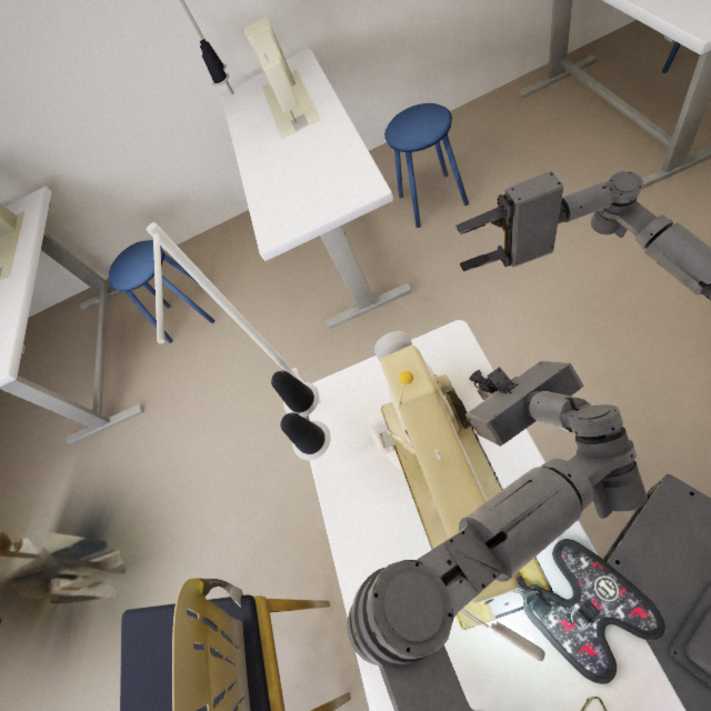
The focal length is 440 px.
| estimated depth of the surface at (320, 160) | 1.61 meters |
| viewer distance to the thread cone seen at (307, 432) | 0.84 meters |
| camera range to the surface at (566, 623) | 0.74 meters |
| the thread cone seen at (307, 432)–the surface at (106, 547) distance | 1.65 meters |
| true distance the surface at (678, 563) to the surface at (380, 650) | 0.94 meters |
